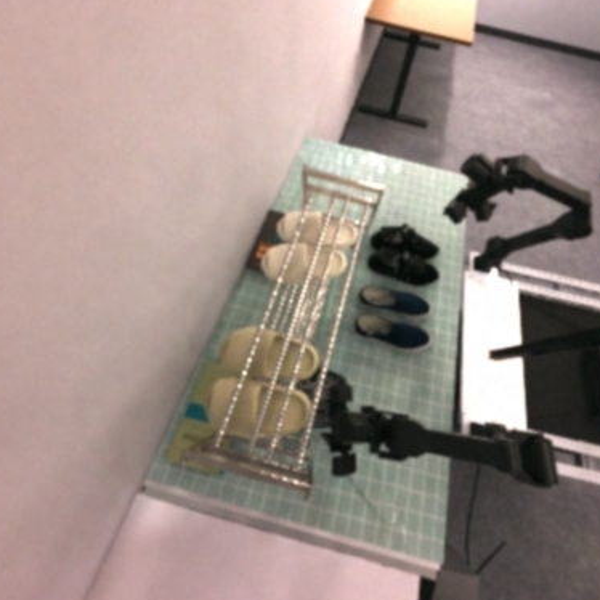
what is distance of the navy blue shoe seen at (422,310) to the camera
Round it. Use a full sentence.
The estimated depth of the navy blue shoe seen at (422,310) from the camera is 36 inches.
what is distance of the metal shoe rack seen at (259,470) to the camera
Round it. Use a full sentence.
The estimated depth of the metal shoe rack seen at (259,470) from the camera is 20 inches.
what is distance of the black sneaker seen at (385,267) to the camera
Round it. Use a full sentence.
The estimated depth of the black sneaker seen at (385,267) from the camera is 37 inches.
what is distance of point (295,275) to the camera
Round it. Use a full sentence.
The estimated depth of point (295,275) from the camera is 29 inches.
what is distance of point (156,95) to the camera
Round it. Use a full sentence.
The estimated depth of point (156,95) from the camera is 17 inches.
